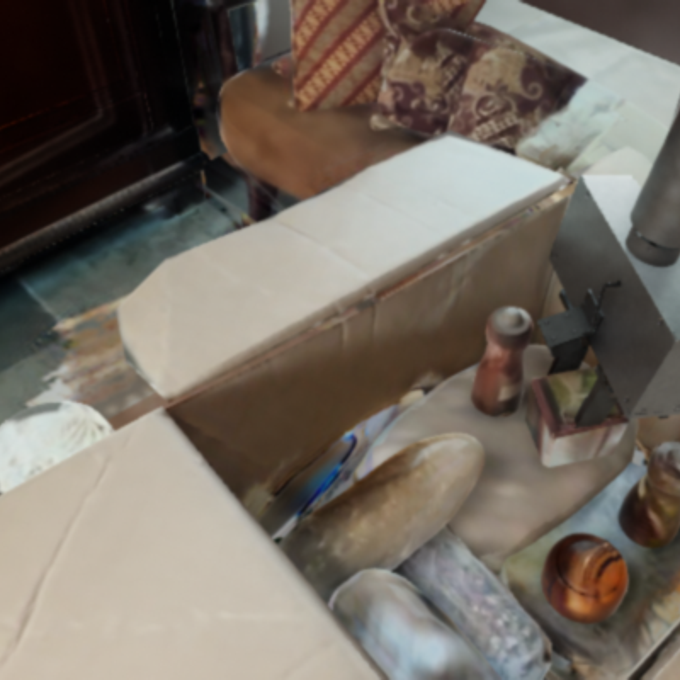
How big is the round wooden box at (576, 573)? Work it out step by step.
Physical size ~ 6.7 cm
Opposite edges: (545, 558), (623, 597)
Size in the image = sqrt((623 - 545)**2 + (597 - 558)**2) = 87 px
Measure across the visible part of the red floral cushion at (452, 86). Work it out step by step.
Physical size ~ 27.0 cm
Opposite edges: (391, 66), (549, 118)
Size in the image = sqrt((549 - 391)**2 + (118 - 66)**2) = 166 px
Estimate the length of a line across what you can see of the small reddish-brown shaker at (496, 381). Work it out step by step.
Physical size ~ 4.6 cm
Opposite edges: (474, 377), (523, 386)
Size in the image = sqrt((523 - 474)**2 + (386 - 377)**2) = 50 px
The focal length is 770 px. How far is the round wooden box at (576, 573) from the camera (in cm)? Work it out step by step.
Depth = focal length * physical size / size in the image = 770 * 6.7 / 87 = 59.3 cm
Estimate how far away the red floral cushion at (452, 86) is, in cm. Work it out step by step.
Depth = focal length * physical size / size in the image = 770 * 27.0 / 166 = 125.2 cm
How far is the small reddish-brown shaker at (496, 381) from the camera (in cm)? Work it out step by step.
Depth = focal length * physical size / size in the image = 770 * 4.6 / 50 = 70.8 cm
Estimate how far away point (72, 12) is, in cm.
132.5
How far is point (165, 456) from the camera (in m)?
0.481
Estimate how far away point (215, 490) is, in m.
0.469
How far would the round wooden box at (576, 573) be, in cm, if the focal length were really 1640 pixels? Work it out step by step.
Depth = focal length * physical size / size in the image = 1640 * 6.7 / 87 = 126.3 cm
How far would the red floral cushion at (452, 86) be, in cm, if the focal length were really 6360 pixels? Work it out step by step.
Depth = focal length * physical size / size in the image = 6360 * 27.0 / 166 = 1034.5 cm
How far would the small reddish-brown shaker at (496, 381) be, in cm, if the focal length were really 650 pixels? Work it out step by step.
Depth = focal length * physical size / size in the image = 650 * 4.6 / 50 = 59.8 cm
